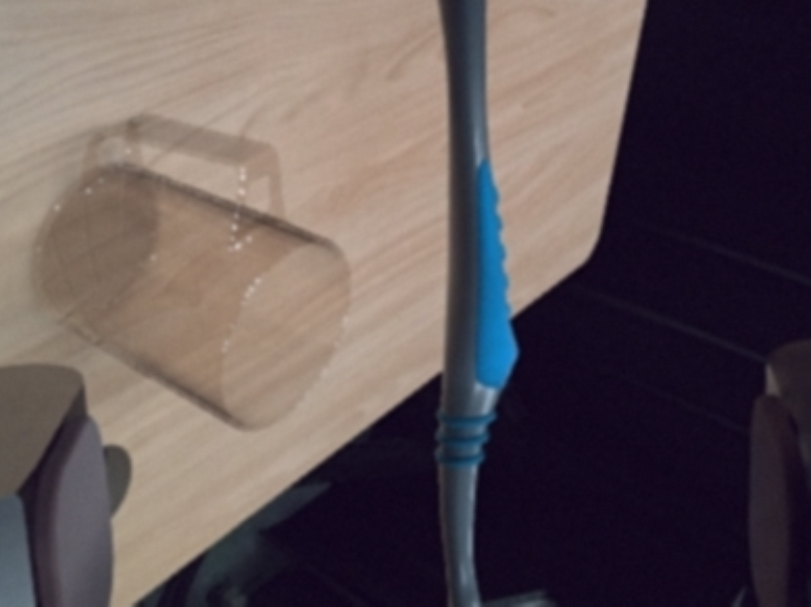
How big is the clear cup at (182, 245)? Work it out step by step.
Physical span ≈ 11.9 cm
Edges: (73, 182), (339, 336)
Span in the image = sqrt((339 - 73)^2 + (336 - 182)^2) = 307 px
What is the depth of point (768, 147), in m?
1.800
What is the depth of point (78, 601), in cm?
16.0
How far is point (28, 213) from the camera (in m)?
0.471
